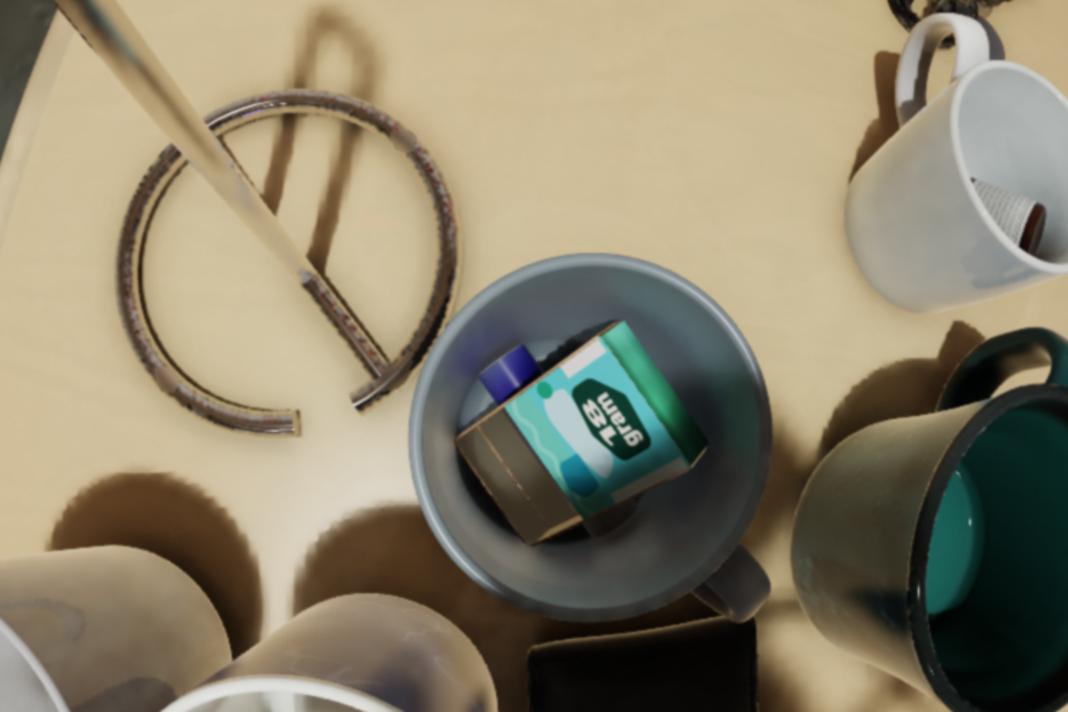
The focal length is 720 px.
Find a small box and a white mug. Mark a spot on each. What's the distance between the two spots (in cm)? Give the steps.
Small box: at (581, 472), depth ~ 20.4 cm
White mug: at (1004, 119), depth ~ 21.8 cm
Offset across the image ~ 21.1 cm
Depth offset = 21.8 - 20.4 = 1.4 cm
Total distance = sqrt(offset across the image**2 + depth offset**2) = sqrt(21.1**2 + 1.4**2) = 21.1 cm
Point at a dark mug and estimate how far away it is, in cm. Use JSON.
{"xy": [1024, 522], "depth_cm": 20.8}
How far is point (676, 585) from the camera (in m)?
0.158
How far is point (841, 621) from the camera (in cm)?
20.2
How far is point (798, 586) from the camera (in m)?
0.232
